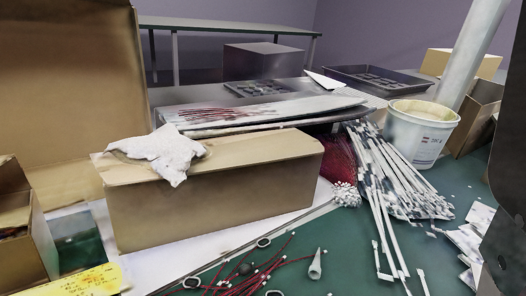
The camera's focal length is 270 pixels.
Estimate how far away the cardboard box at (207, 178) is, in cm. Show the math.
Physical size ≈ 24.0 cm
Opposite edges: (106, 204), (324, 149)
Apparent size = √((324 − 106)² + (204 − 149)²) = 225 px
Depth = focal length × physical size ÷ apparent size = 270 × 24.0 ÷ 225 = 28.8 cm
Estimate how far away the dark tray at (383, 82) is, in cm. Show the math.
Physical size ≈ 39.5 cm
Opposite edges: (321, 66), (418, 92)
Apparent size = √((418 − 321)² + (92 − 66)²) = 100 px
Depth = focal length × physical size ÷ apparent size = 270 × 39.5 ÷ 100 = 106.7 cm
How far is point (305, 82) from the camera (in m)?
1.026
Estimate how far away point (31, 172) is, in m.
0.311
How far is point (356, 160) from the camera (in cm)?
47.3
